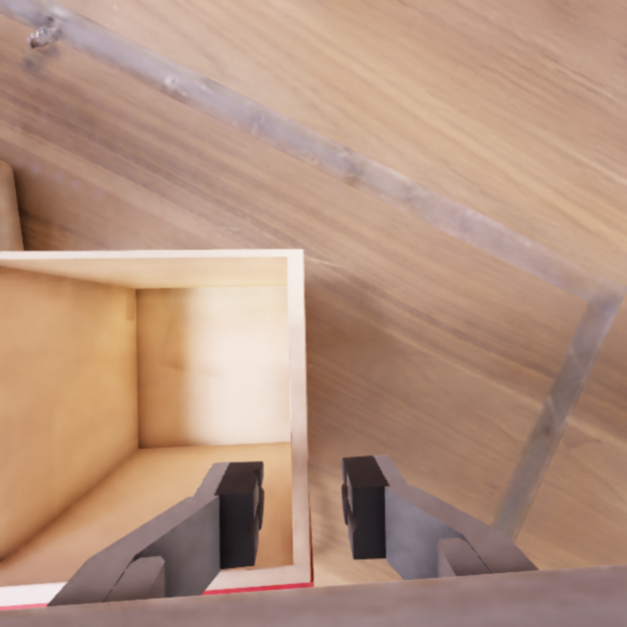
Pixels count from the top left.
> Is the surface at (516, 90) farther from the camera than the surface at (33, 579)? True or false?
true
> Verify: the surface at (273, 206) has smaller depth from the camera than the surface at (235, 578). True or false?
false
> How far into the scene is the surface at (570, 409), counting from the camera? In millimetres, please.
about 183 mm
